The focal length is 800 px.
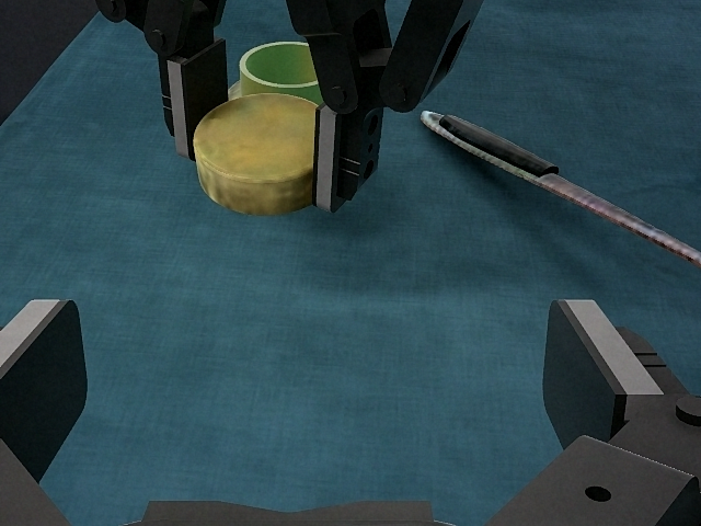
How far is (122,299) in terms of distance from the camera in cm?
30.3

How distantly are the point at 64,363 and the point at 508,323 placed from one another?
0.641 feet

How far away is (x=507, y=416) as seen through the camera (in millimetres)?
266

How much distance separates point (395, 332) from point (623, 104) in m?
0.219

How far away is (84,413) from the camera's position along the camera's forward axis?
261 mm

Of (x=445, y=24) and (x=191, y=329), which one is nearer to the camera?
(x=445, y=24)

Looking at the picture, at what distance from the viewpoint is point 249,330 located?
0.960 ft

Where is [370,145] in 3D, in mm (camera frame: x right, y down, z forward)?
(6, -36, 245)

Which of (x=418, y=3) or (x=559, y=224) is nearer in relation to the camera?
(x=418, y=3)

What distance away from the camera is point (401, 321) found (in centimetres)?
29.9

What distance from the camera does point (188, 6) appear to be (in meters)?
0.234

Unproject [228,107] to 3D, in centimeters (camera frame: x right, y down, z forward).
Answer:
(-4.1, -5.2, 26.9)

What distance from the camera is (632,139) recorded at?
0.404 metres

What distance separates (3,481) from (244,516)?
2.5 cm

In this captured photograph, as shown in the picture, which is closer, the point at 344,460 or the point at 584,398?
the point at 584,398

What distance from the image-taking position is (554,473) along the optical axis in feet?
0.266

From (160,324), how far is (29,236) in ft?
0.261
